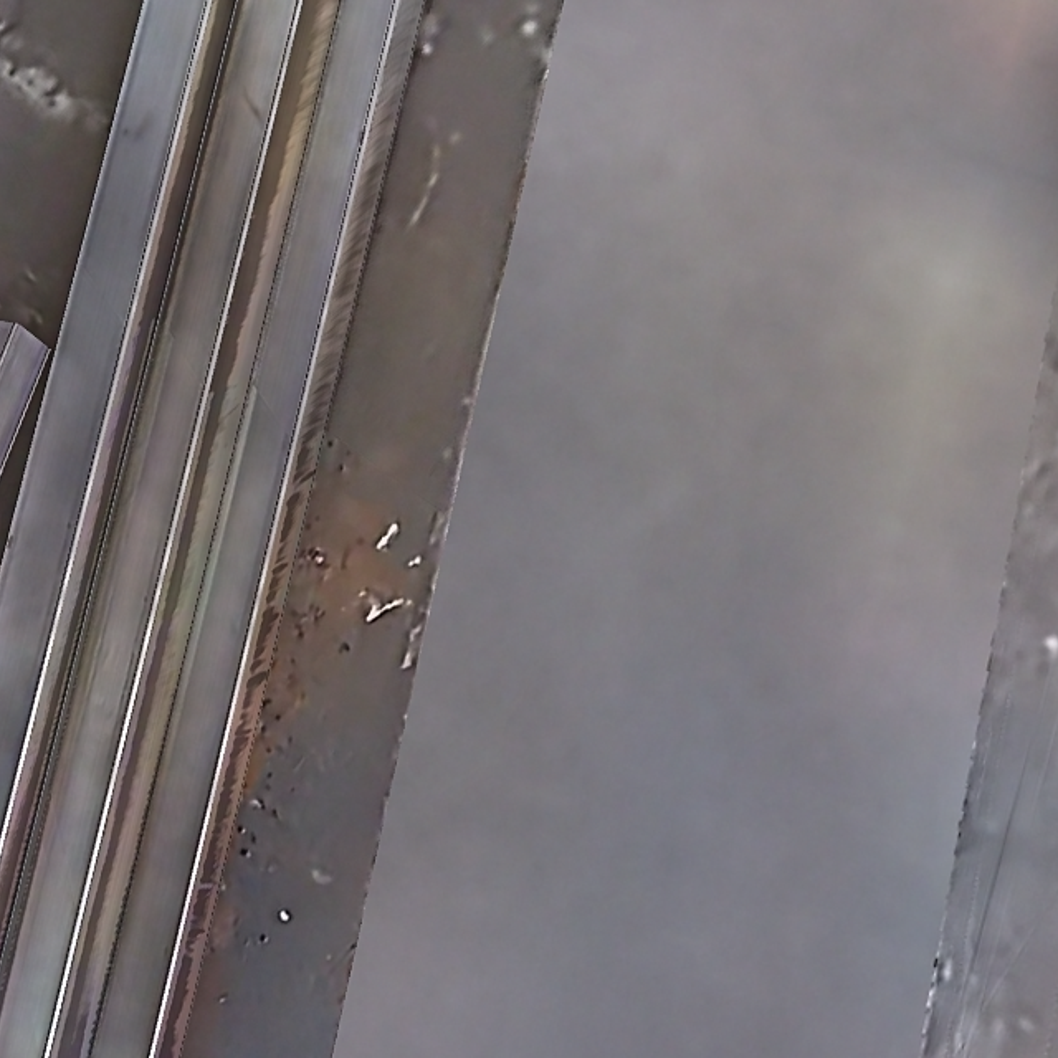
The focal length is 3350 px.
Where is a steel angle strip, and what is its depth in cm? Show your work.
Pixel: (200, 748)
Edge pixels: (218, 519), (300, 538)
Span in pixels = sqrt((300 - 218)**2 + (538 - 519)**2) = 84 px
True span ~ 4.9 cm
Depth = focal length * true span / span in pixels = 3350 * 4.9 / 84 = 195.4 cm
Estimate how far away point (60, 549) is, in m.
1.874
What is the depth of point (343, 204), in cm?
193.6
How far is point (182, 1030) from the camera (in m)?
1.844
